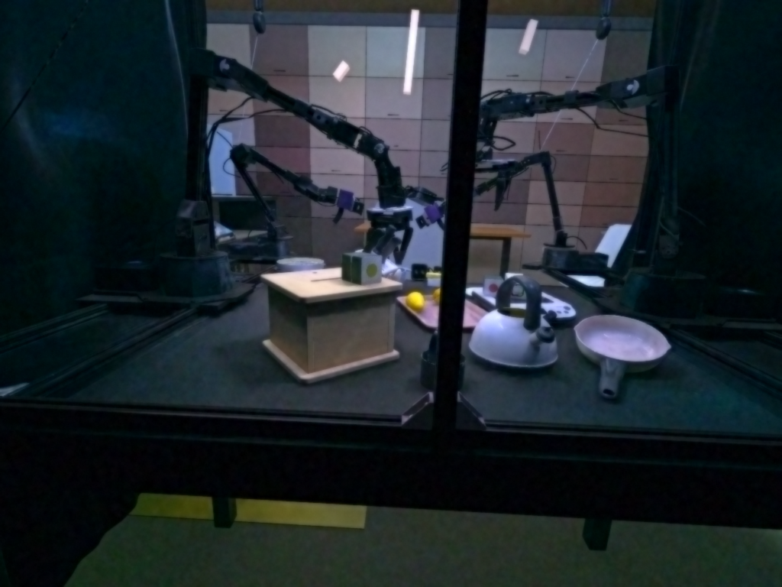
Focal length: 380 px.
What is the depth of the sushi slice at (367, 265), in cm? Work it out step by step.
Real span ~ 4.0 cm
Edges: (367, 254), (367, 285)
Apparent span = 285 - 254 = 31 px
Depth = focal length * real span / apparent span = 380 * 4.0 / 31 = 49.0 cm
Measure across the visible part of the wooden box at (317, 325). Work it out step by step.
Real span ~ 18.1 cm
Edges: (269, 327), (394, 324)
Apparent span = sqrt((394 - 269)**2 + (327 - 324)**2) = 125 px
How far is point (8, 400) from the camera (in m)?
0.38
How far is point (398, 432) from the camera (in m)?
0.36
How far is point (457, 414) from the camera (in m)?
0.35
